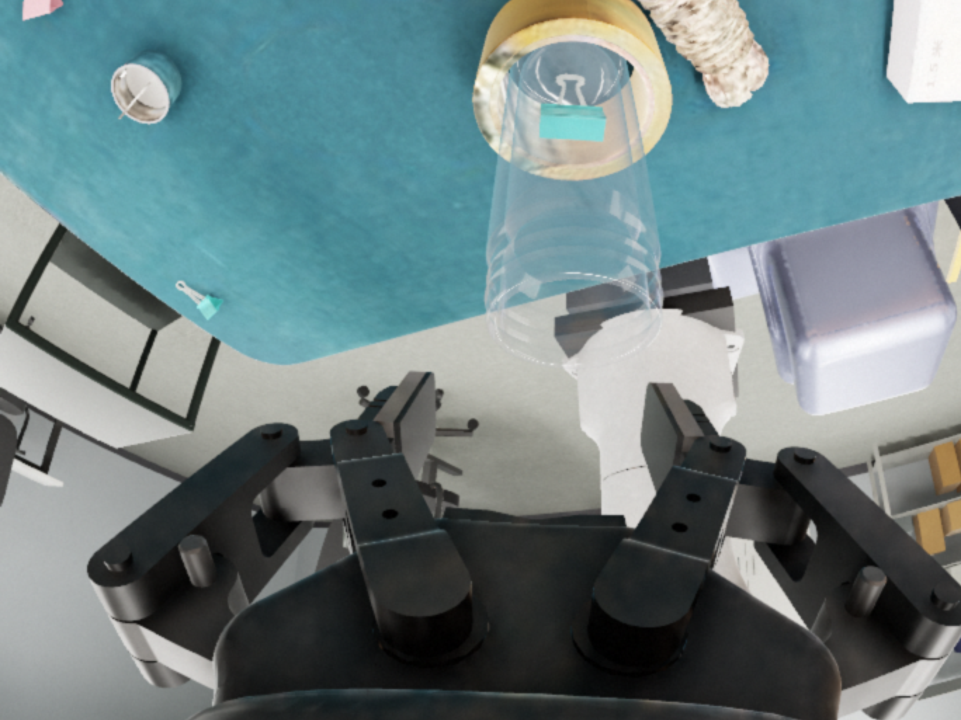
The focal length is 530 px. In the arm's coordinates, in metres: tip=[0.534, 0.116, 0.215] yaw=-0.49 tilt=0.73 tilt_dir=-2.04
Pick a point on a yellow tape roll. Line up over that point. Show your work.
Yellow tape roll: pixel (573, 4)
Where the gripper would land: (549, 54)
Gap right in the picture: about 0.011 m
Gap up in the picture: about 0.042 m
Picture right, in the arm's axes = (cos(yaw), sin(yaw)) = (cos(-0.49), sin(-0.49)) = (0.882, -0.471)
Picture up, in the arm's axes = (-sin(yaw), cos(yaw)) = (0.471, 0.882)
Move = gap right * picture right + gap up * picture up = 0.011 * (0.882, -0.471) + 0.042 * (0.471, 0.882) = (0.029, 0.032) m
New position = tip + move = (0.534, 0.116) + (0.029, 0.032) = (0.563, 0.148) m
Length of the move = sqrt(0.029^2 + 0.032^2) = 0.043 m
Lined up before the move (within 0.02 m)? 0.043 >= 0.02, so no
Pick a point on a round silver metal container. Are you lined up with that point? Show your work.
Round silver metal container: pixel (156, 72)
Where the gripper would land: (549, 54)
Gap right in the picture: about -0.252 m
Gap up in the picture: about 0.016 m (measured in the arm's xy plane; from this camera angle, the point appears below the landing spot)
Picture right, in the arm's axes = (cos(yaw), sin(yaw)) = (cos(-0.49), sin(-0.49)) = (0.882, -0.471)
Picture up, in the arm's axes = (-sin(yaw), cos(yaw)) = (0.471, 0.882)
Move = gap right * picture right + gap up * picture up = -0.252 * (0.882, -0.471) + 0.016 * (0.471, 0.882) = (-0.215, 0.133) m
New position = tip + move = (0.534, 0.116) + (-0.215, 0.133) = (0.319, 0.249) m
Length of the move = sqrt((-0.215)^2 + 0.133^2) = 0.253 m
Lined up (within 0.02 m)? 0.253 >= 0.02, so no
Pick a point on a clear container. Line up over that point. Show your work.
Clear container: pixel (555, 184)
Where the gripper would land: (549, 54)
Gap right in the picture: about 0.003 m
Gap up in the picture: about 0.021 m (measured in the arm's xy plane; from this camera angle, the point appears below the landing spot)
Picture right, in the arm's axes = (cos(yaw), sin(yaw)) = (cos(-0.49), sin(-0.49)) = (0.882, -0.471)
Picture up, in the arm's axes = (-sin(yaw), cos(yaw)) = (0.471, 0.882)
Move = gap right * picture right + gap up * picture up = 0.003 * (0.882, -0.471) + 0.021 * (0.471, 0.882) = (0.013, 0.017) m
New position = tip + move = (0.534, 0.116) + (0.013, 0.017) = (0.547, 0.133) m
Length of the move = sqrt(0.013^2 + 0.017^2) = 0.021 m
Lined up before the move (within 0.02 m)? 0.021 >= 0.02, so no
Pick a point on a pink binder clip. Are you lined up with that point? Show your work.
Pink binder clip: pixel (38, 0)
Where the gripper would land: (549, 54)
Gap right in the picture: about -0.341 m
Gap up in the picture: about 0.096 m
Picture right, in the arm's axes = (cos(yaw), sin(yaw)) = (cos(-0.49), sin(-0.49)) = (0.882, -0.471)
Picture up, in the arm's axes = (-sin(yaw), cos(yaw)) = (0.471, 0.882)
Move = gap right * picture right + gap up * picture up = -0.341 * (0.882, -0.471) + 0.096 * (0.471, 0.882) = (-0.256, 0.245) m
New position = tip + move = (0.534, 0.116) + (-0.256, 0.245) = (0.278, 0.361) m
Length of the move = sqrt((-0.256)^2 + 0.245^2) = 0.354 m
Lined up (within 0.02 m)? 0.354 >= 0.02, so no
